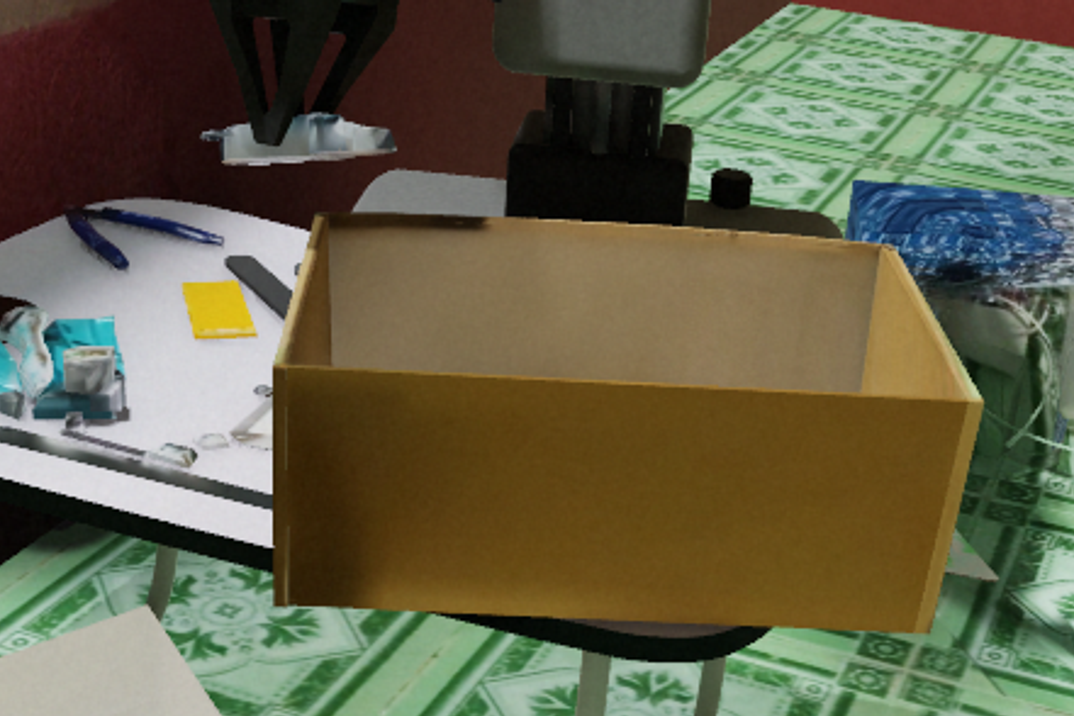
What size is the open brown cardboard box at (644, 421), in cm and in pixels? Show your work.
True size ≈ 30.7 cm
Endpoints: (273, 407), (975, 435)
Apparent size = √((975 - 273)² + (435 - 407)²) = 703 px
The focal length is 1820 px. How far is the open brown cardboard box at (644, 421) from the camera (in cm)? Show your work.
Distance from the camera = focal length · true size / apparent size = 1820 · 30.7 / 703 = 79.5 cm
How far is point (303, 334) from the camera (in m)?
0.832
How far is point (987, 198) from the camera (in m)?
1.892
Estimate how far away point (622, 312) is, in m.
0.980
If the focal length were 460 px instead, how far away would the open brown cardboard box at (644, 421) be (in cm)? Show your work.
Distance from the camera = focal length · true size / apparent size = 460 · 30.7 / 703 = 20.1 cm
